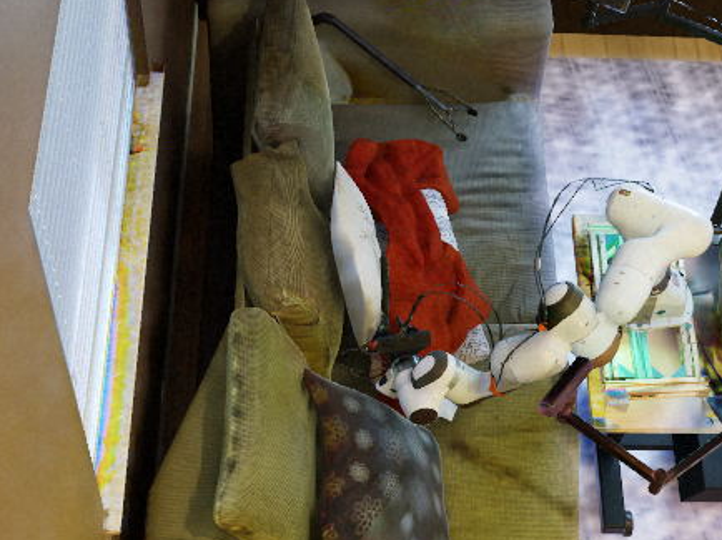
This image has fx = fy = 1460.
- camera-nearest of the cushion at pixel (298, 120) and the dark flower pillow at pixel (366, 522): dark flower pillow
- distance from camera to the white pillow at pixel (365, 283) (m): 3.59
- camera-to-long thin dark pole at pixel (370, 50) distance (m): 4.22
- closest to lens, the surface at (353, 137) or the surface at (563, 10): surface at (353, 137)
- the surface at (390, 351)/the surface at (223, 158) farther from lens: surface at (223, 158)
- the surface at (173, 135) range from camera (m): 4.51
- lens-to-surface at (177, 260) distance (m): 4.63
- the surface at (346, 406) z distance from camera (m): 3.49
